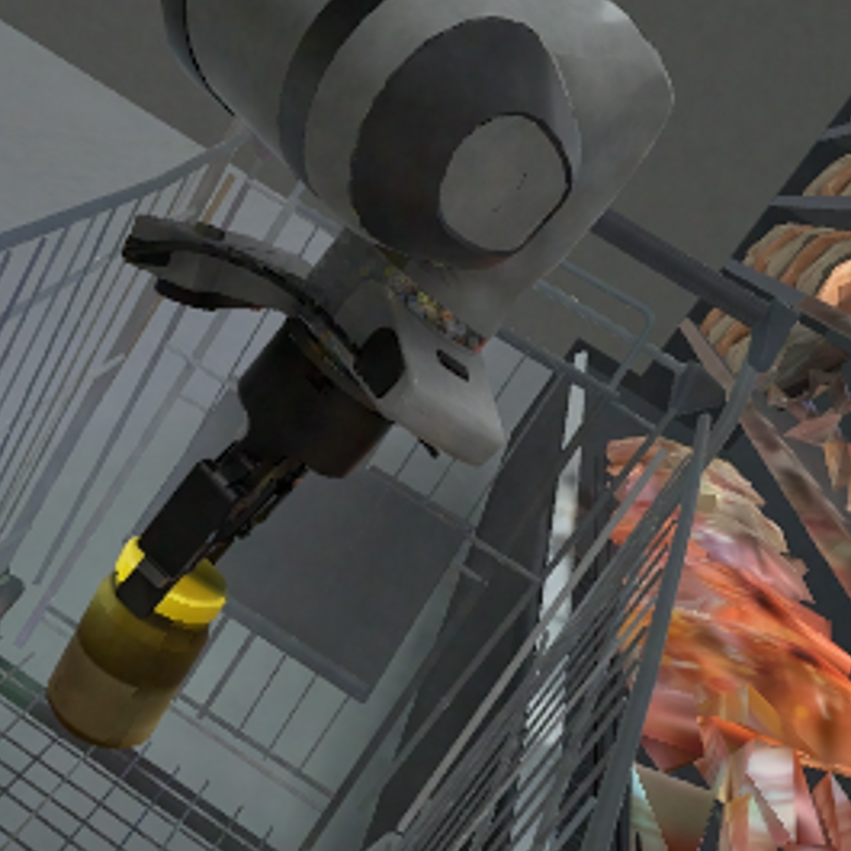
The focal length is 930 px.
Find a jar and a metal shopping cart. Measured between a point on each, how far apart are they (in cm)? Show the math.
Jar: at (97, 704), depth ≈ 50.9 cm
Metal shopping cart: at (367, 547), depth ≈ 69.9 cm
Gap across the image ≈ 17.9 cm
Depth gap = 69.9 - 50.9 = 19.0 cm
Straight-line distance = √(gap across the image² + depth gap²) = √(17.9² + 19.0²) = 26.1 cm
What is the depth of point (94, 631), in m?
0.505
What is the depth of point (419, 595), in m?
0.694
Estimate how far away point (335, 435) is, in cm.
44.2
